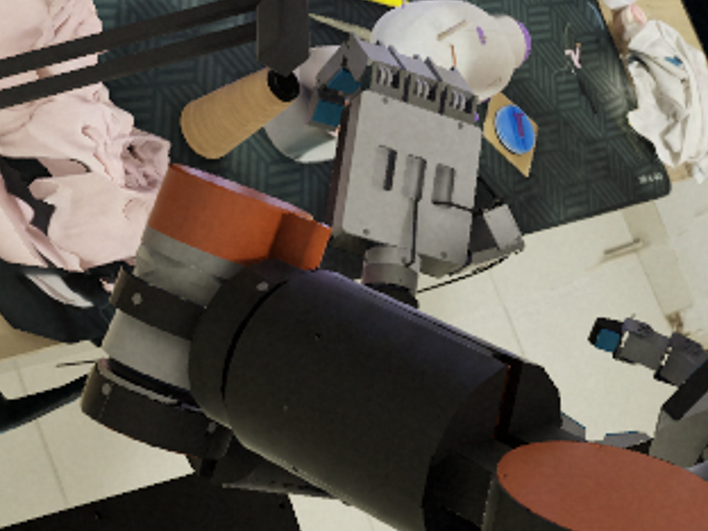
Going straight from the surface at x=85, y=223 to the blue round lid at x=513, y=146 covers 2 ft.
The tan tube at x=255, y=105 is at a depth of 5 ft.
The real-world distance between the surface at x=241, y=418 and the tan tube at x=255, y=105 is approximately 2 ft.
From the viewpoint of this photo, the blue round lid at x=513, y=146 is 6 ft away.
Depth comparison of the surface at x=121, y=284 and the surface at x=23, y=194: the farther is the surface at x=23, y=194.
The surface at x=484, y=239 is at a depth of 4 ft.
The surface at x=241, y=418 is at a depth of 3 ft.
